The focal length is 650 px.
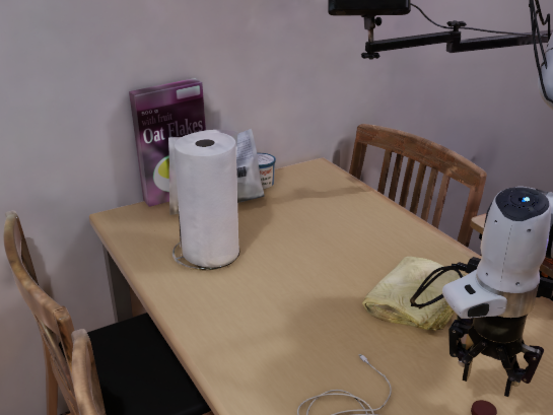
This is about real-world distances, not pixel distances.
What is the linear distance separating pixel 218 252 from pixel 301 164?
62.2 cm

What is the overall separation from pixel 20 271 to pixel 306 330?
0.595m

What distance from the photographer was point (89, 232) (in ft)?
5.811

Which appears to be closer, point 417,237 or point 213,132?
point 213,132

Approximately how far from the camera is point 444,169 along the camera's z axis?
1.838m

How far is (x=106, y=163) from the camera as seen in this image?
5.625 ft

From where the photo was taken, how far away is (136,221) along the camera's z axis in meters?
1.704

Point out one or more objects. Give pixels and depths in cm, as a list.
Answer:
- white paper towel roll (211, 191): 140.8 cm
- wooden chair (471, 174): 176.0 cm

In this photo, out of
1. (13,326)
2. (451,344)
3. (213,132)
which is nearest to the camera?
(451,344)

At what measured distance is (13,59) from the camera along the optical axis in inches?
58.47

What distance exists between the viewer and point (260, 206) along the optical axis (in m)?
1.781

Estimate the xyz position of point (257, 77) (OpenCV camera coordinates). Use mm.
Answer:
(-56, -367, 1858)

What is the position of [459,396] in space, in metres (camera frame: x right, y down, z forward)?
(0.318, 0.331, 1.158)

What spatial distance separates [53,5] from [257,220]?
0.717 metres

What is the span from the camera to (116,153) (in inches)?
67.66

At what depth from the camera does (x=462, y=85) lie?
7.603 feet

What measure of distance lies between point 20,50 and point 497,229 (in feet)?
3.697

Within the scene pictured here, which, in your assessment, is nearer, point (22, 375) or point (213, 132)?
point (213, 132)
